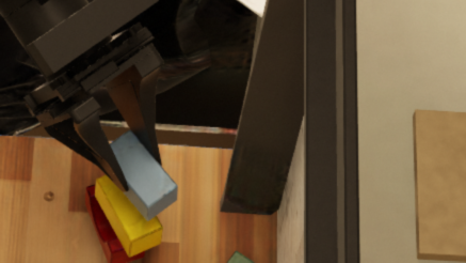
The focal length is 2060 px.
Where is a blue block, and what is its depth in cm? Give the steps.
Pixel: (147, 187)
Edge pixels: (128, 184), (156, 160)
Span in pixels = sqrt((156 - 128)^2 + (184 - 160)^2) = 37 px
Real span: about 2.8 cm
Depth = focal length * real span / span in pixels = 2060 * 2.8 / 37 = 155.9 cm
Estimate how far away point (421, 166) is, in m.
2.303
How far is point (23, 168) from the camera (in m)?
1.653
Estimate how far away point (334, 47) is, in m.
1.322
